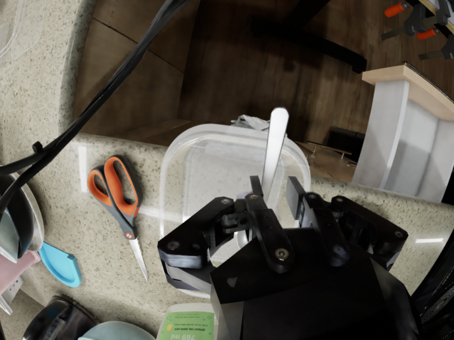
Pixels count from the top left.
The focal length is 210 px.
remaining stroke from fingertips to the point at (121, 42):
22.9 cm
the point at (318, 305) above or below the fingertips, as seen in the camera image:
Below
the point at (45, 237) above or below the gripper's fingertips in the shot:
Below
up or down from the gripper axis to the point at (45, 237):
Down
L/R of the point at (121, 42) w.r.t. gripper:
Left
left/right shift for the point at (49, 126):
29.7 cm to the left
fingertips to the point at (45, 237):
42.6 cm
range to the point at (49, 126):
21.2 cm
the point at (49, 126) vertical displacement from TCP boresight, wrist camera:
5.9 cm up
